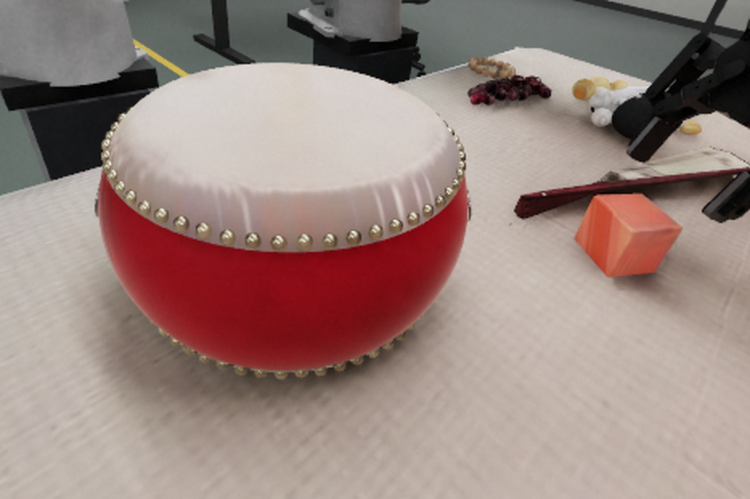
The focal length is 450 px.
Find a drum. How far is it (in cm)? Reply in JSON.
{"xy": [315, 259], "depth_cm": 20.8}
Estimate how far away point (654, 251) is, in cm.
37.2
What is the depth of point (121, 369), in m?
0.271
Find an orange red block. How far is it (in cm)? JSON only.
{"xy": [622, 230], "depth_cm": 36.2}
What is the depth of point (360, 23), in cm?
80.0
